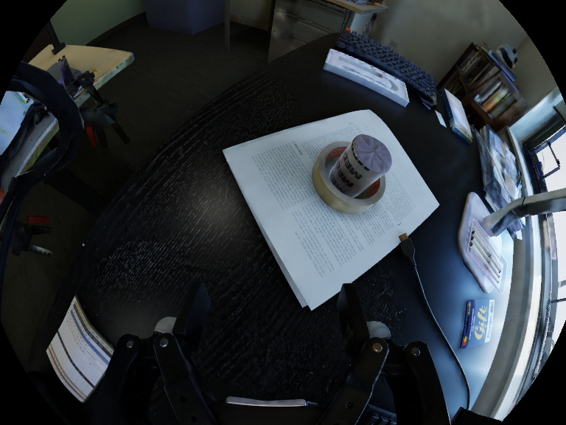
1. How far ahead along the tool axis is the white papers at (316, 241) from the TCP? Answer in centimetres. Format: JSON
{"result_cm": 10.2}
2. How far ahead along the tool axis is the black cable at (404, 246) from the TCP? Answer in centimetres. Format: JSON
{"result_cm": 10.6}
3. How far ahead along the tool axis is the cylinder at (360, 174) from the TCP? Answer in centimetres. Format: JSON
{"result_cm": 11.2}
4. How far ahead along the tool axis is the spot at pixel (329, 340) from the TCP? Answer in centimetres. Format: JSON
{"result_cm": 2.0}
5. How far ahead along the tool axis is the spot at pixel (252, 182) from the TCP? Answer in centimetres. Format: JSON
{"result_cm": 14.7}
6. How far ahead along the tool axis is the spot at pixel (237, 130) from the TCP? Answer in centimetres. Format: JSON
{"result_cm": 21.1}
